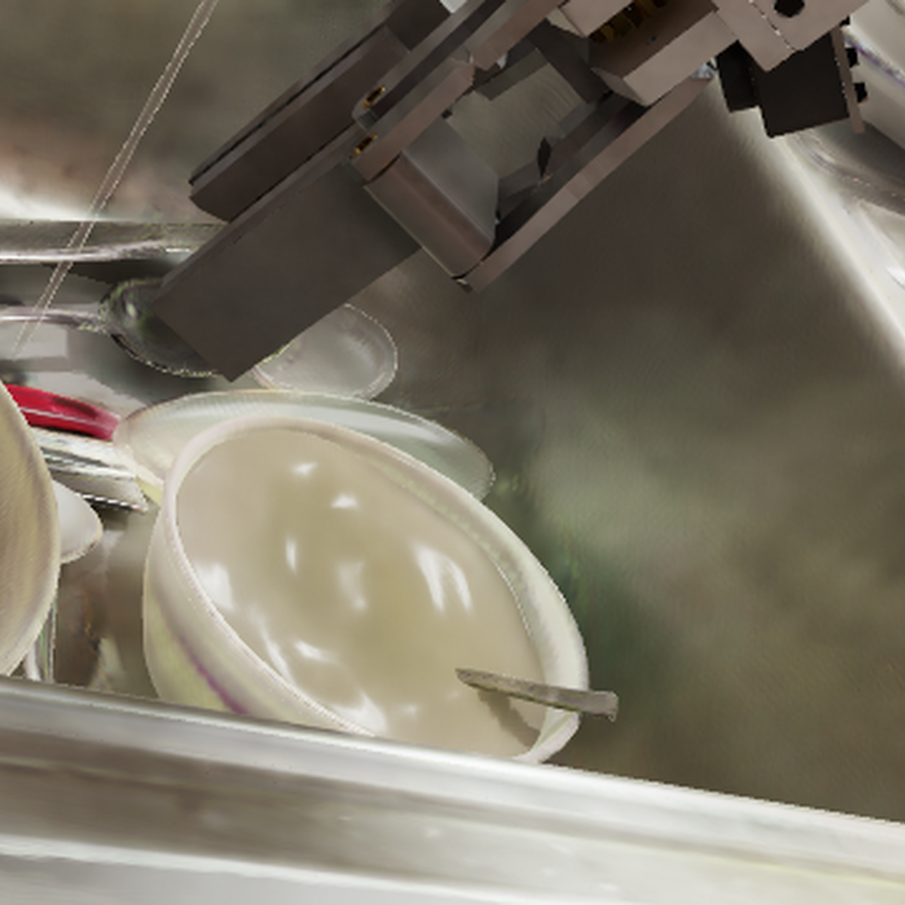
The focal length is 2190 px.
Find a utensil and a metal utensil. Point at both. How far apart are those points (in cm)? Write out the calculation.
Utensil: pixel (569, 697), depth ≈ 52.9 cm
Metal utensil: pixel (64, 448), depth ≈ 56.6 cm
Gap in the image plane ≈ 14.2 cm
Depth gap = 56.6 - 52.9 = 3.7 cm
Distance = sqrt(gap in the image plane^2 + depth gap^2) = sqrt(14.2^2 + 3.7^2) = 14.7 cm
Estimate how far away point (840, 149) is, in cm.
61.4
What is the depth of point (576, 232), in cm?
65.3
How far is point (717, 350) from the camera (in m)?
0.589
